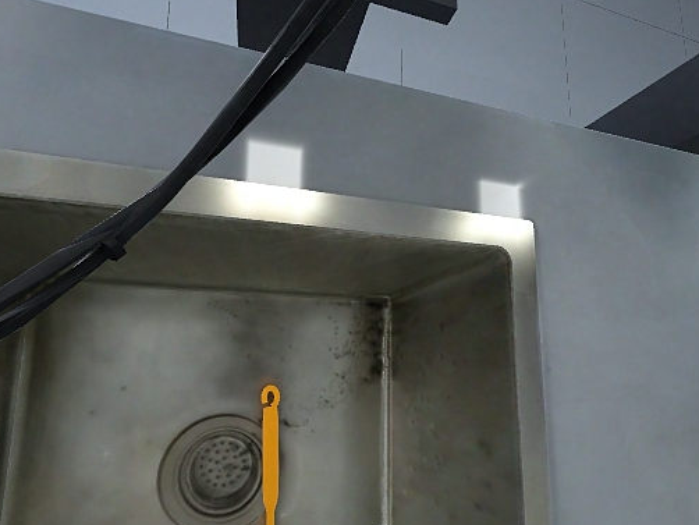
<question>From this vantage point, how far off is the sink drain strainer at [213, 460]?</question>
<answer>32.8 centimeters</answer>
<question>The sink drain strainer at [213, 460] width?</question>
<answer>7.7 centimeters</answer>
